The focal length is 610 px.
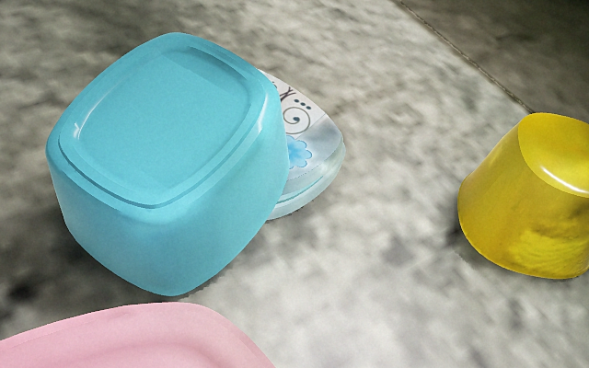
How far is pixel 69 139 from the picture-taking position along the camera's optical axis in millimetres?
308

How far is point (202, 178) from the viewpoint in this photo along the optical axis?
301 mm

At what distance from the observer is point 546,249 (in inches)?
15.74

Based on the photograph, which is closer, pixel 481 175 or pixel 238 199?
pixel 238 199

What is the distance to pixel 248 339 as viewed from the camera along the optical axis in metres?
0.236

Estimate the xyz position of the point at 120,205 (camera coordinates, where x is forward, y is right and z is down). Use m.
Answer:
(0.294, -0.084, 0.010)

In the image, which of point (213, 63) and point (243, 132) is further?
point (213, 63)

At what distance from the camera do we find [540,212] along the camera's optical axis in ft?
1.259

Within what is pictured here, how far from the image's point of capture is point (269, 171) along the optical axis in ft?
1.141

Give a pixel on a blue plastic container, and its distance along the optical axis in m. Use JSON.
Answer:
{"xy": [136, 138], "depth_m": 0.314}

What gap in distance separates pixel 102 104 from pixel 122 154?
34mm

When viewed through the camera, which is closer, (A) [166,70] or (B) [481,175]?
(A) [166,70]

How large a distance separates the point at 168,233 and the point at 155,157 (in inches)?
1.55

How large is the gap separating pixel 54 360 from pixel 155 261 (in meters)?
0.116

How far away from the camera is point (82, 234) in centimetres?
34.2

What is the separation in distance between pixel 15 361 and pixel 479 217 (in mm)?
309

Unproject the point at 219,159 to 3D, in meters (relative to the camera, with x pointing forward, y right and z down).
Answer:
(0.307, -0.038, -0.012)

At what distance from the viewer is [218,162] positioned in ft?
1.003
